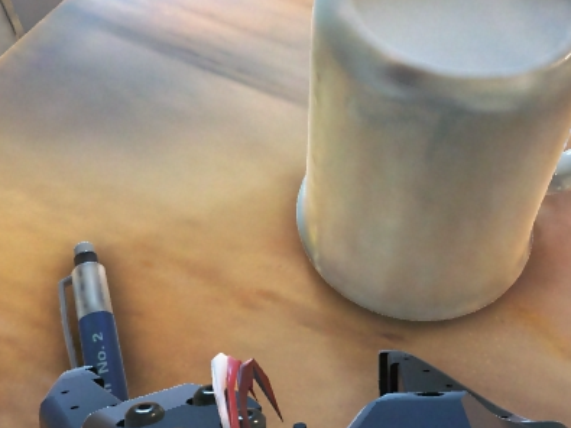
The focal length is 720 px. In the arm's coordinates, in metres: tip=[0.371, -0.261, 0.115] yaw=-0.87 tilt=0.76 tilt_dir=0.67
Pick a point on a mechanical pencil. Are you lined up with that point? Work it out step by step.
Mechanical pencil: at (101, 315)
Where the gripper would land if lowered straight down: (309, 410)
Error right in the image ≈ -0.062 m
Error up in the image ≈ 0.023 m
Image right, in the arm's axes = (cos(yaw), sin(yaw)) = (cos(-0.87), sin(-0.87)) = (0.645, -0.764)
Image up, in the arm's axes = (-sin(yaw), cos(yaw)) = (0.764, 0.645)
Move = error right * image right + error up * image up = -0.062 * (0.645, -0.764) + 0.023 * (0.764, 0.645) = (-0.022, 0.062) m
New position = tip + move = (0.371, -0.261) + (-0.022, 0.062) = (0.349, -0.199) m
Length of the move = sqrt((-0.022)^2 + 0.062^2) = 0.066 m
Lined up (within 0.02 m)? 0.066 >= 0.02, so no
